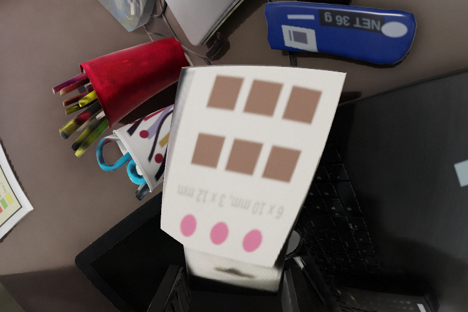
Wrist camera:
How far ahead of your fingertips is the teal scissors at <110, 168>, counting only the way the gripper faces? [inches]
Still 4.2 inches.

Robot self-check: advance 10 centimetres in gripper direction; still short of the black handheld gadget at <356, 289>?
no

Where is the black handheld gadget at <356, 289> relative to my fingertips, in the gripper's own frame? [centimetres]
Shift 13.6 centimetres right, 9.4 centimetres down and 7.3 centimetres forward.

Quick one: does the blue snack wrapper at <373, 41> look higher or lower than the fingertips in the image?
The blue snack wrapper at <373, 41> is higher in the image.

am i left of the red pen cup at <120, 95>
no

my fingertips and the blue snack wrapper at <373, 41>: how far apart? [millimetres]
My estimate: 163 millimetres.

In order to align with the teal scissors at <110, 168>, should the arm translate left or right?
Hmm, left.

